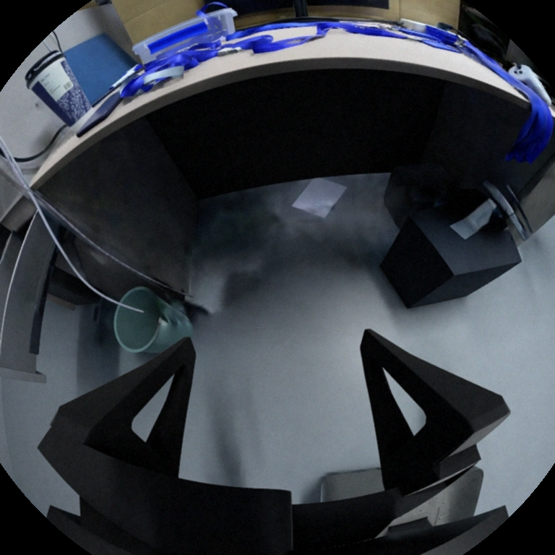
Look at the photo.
> how far do I still have to push forward to be even with point (x=399, y=51)
A rough figure will do.
Roughly 9 inches
> how far to strafe and how far to raise or lower to aim at the dark phone
A rough figure will do.
11 inches left and 8 inches up
> In tool terms, how much left/right and up/down until the tool tip points at point (x=405, y=59)? A rough figure will do.
6 inches right and 10 inches up
> vertical offset, wrist-cam image, gripper line to point (x=267, y=59)
A rough figure will do.
9 inches up
> What's the image-vertical offset of point (x=399, y=51) from the gripper's line in the wrist camera? A rough figure will do.
11 inches up
> Say the depth of point (x=267, y=59). A rough figure will do.
Roughly 7 inches
> How far left or right should I steer the arm to line up with point (x=399, y=51)? A rough figure will do.
7 inches right
